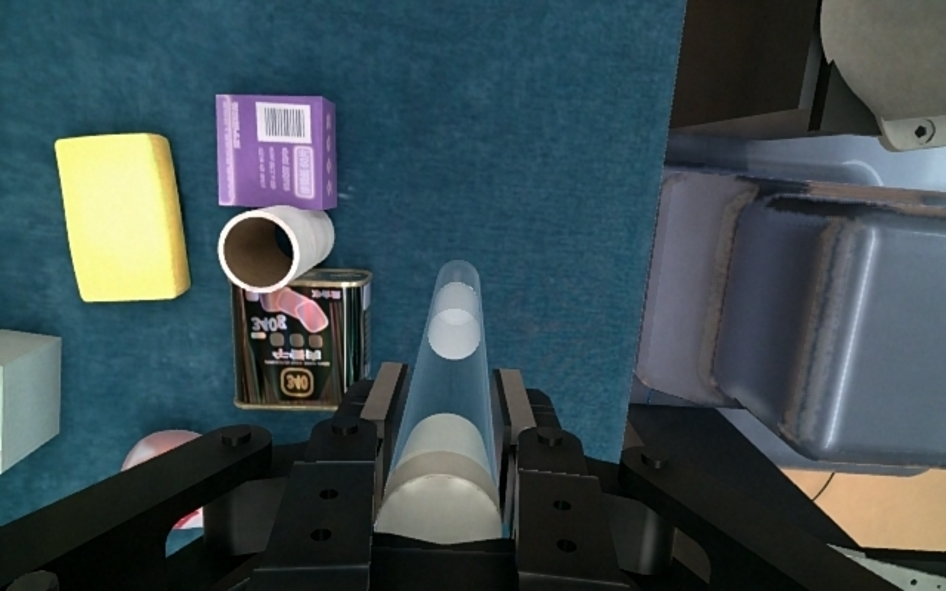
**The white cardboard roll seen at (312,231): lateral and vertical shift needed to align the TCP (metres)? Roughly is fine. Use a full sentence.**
The end effector points straight at the white cardboard roll seen at (312,231) after shifting 0.09 m to the left and 0.02 m up.

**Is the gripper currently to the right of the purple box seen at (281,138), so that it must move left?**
Yes

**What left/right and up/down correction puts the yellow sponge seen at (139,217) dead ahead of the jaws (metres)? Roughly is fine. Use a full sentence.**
Aligning the claw with the yellow sponge seen at (139,217) in the end effector's frame takes 0.21 m to the left and 0.02 m up.

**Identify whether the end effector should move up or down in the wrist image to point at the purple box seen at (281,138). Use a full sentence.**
In the camera picture, the vertical way to aim at the purple box seen at (281,138) is up.

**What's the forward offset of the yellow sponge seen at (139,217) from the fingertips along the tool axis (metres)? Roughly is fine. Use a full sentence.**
Ignoring sideways offset, the yellow sponge seen at (139,217) is ahead of the fingertips along the gripper's axis by 0.26 m.

